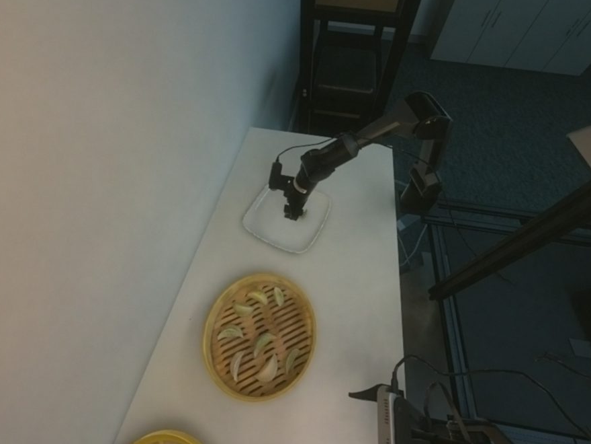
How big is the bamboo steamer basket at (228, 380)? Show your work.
Real size ~ 26.3 cm
Edge pixels: (202, 337), (316, 337)
Size in the image = 316 - 202 = 114 px
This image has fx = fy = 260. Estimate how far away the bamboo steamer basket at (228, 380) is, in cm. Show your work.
Depth = focal length * real size / size in the image = 260 * 26.3 / 114 = 60.0 cm
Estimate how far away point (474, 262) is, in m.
0.558
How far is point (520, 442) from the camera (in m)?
0.547
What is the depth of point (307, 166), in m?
0.595
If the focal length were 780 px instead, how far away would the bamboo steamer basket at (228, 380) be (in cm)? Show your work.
Depth = focal length * real size / size in the image = 780 * 26.3 / 114 = 179.9 cm
